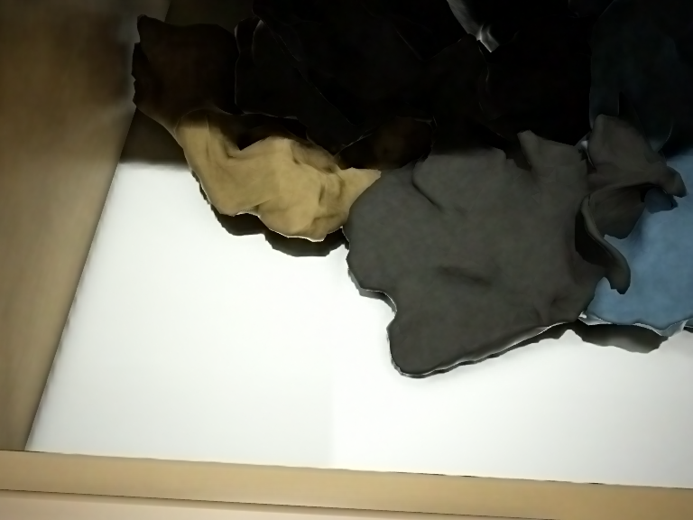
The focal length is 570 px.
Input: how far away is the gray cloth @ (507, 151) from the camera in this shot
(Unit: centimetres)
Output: 28.3 centimetres
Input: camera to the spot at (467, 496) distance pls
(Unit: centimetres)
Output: 10.9 centimetres
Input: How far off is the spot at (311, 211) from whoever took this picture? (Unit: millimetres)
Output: 268 millimetres
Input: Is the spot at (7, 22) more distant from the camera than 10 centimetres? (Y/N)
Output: Y
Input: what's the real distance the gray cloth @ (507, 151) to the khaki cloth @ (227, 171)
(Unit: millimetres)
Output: 139 millimetres
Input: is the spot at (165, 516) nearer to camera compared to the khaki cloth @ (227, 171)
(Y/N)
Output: Y
